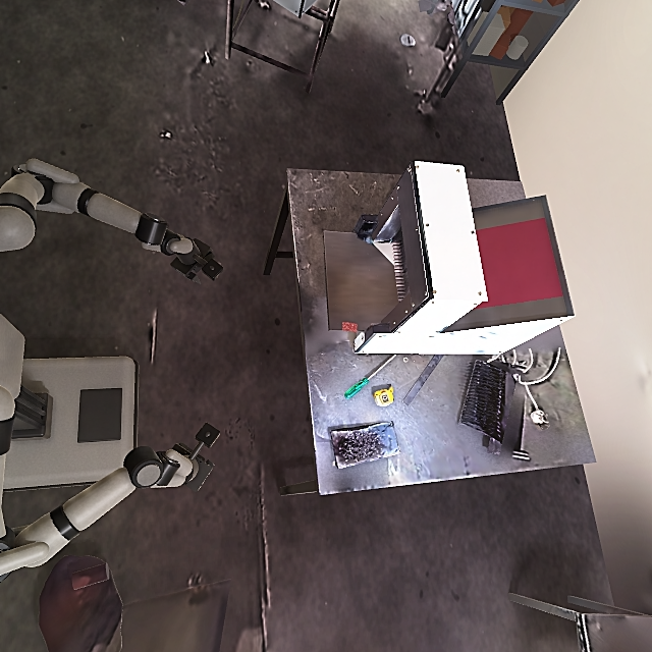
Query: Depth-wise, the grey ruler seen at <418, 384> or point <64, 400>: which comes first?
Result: The grey ruler seen at <418, 384>.
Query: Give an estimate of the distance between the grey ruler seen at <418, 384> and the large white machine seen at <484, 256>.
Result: About 0.45 metres.
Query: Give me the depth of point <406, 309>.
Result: About 1.30 metres.
